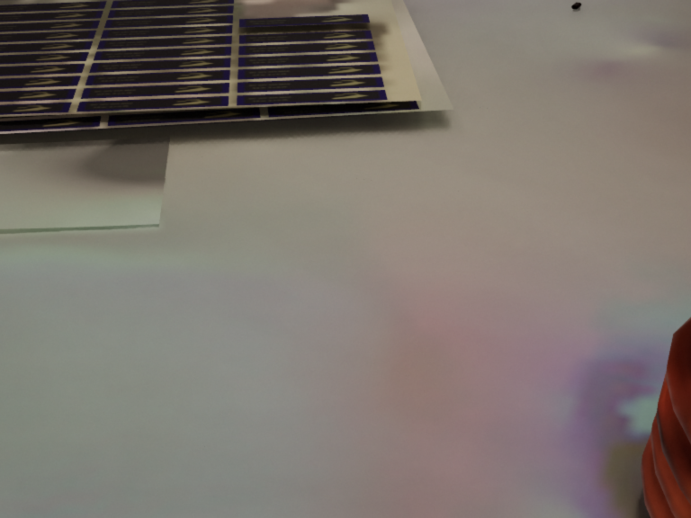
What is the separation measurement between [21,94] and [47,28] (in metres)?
0.074

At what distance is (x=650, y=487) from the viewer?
25.2cm

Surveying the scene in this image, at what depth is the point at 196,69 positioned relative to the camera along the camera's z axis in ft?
1.538

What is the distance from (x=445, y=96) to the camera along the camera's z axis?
45.0 cm

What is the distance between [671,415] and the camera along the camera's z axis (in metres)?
0.249

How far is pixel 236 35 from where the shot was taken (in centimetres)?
50.2

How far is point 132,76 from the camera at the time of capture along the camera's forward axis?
1.519ft

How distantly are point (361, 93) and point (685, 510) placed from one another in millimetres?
238

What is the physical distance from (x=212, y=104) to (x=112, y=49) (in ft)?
0.242

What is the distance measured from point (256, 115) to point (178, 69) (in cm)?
4.9

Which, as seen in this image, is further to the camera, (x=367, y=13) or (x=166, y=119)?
(x=367, y=13)

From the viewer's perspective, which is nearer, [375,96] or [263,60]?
[375,96]

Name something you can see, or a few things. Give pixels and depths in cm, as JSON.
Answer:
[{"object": "white backing sheet", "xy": [6, 172], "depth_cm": 41.4}, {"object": "dark label sticker", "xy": [358, 18], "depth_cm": 51.0}]

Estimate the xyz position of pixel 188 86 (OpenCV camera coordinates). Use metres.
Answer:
(-0.055, -0.061, 0.453)

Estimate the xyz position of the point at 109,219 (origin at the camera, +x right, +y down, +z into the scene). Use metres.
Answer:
(-0.071, -0.012, 0.383)

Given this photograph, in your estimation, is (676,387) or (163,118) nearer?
(676,387)

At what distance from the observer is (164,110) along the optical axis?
43.4 centimetres

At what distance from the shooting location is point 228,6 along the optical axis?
21.06 inches
